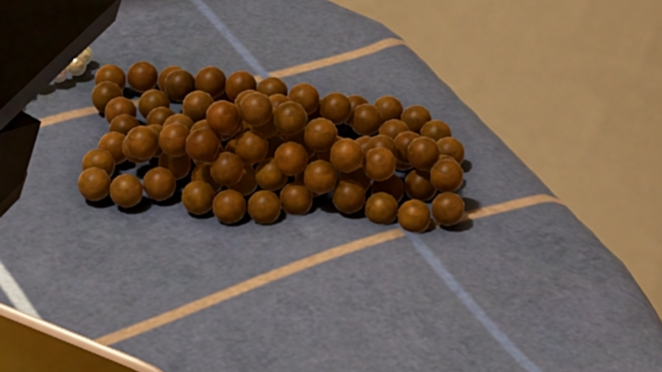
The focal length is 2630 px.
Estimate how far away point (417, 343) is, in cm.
61.9
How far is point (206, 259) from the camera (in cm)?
64.5
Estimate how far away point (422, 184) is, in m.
0.664
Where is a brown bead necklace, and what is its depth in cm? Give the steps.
Location: (314, 162)
Opposite edges: (109, 127), (462, 182)
Apparent size = √((462 − 109)² + (182 − 127)²) = 357 px
Real size ≈ 9.5 cm
Distance = focal length × real size ÷ apparent size = 2630 × 9.5 ÷ 357 = 70.0 cm
